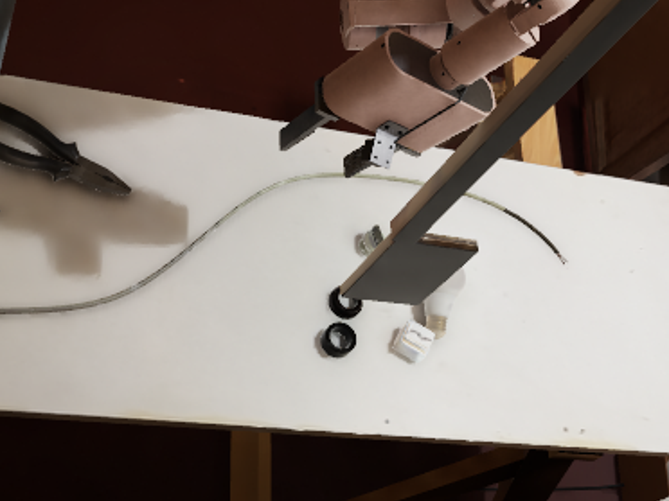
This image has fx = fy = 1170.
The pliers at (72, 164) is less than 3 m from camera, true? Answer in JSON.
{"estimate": true}
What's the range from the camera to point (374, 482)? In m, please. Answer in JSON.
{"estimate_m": 2.22}
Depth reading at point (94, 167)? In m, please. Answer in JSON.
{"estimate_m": 1.38}
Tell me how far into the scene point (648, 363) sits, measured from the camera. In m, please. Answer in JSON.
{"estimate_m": 1.56}
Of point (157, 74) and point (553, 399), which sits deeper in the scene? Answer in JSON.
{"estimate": "point (157, 74)"}
